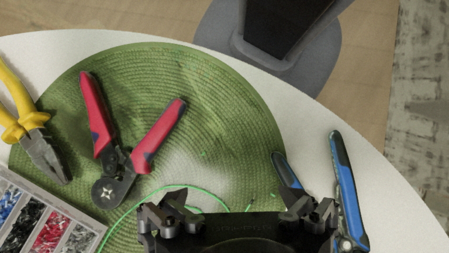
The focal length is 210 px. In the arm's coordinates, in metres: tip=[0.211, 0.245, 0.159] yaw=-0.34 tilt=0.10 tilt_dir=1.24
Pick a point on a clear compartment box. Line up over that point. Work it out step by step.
Clear compartment box: at (31, 190)
Where the gripper would land: (230, 175)
Offset right in the picture ≈ -0.257 m
Offset up in the picture ≈ -0.010 m
Picture right, in the arm's axes = (cos(yaw), sin(yaw)) = (cos(-0.34), sin(-0.34)) = (0.943, -0.333)
Picture up, in the arm's axes = (-sin(yaw), cos(yaw)) = (0.333, 0.943)
Move = offset right × picture right + offset up × picture up = -0.257 × (0.943, -0.333) + (-0.010) × (0.333, 0.943) = (-0.246, 0.076) m
Target = tip + move = (0.211, 0.245) + (-0.246, 0.076) = (-0.035, 0.321) m
Length of the move = √((-0.246)² + 0.076²) = 0.257 m
Already lined up (within 0.02 m)? 0.257 ≥ 0.02, so no
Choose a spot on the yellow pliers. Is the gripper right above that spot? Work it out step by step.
Yellow pliers: at (57, 170)
Where the gripper would land: (230, 175)
Offset right in the picture ≈ -0.215 m
Offset up in the picture ≈ 0.016 m
Picture right, in the arm's axes = (cos(yaw), sin(yaw)) = (cos(-0.34), sin(-0.34)) = (0.943, -0.333)
Picture up, in the arm's axes = (-sin(yaw), cos(yaw)) = (0.333, 0.943)
Move = offset right × picture right + offset up × picture up = -0.215 × (0.943, -0.333) + 0.016 × (0.333, 0.943) = (-0.197, 0.087) m
Target = tip + move = (0.211, 0.245) + (-0.197, 0.087) = (0.014, 0.332) m
Length of the move = √((-0.197)² + 0.087²) = 0.215 m
Lined up (within 0.02 m)? 0.215 ≥ 0.02, so no
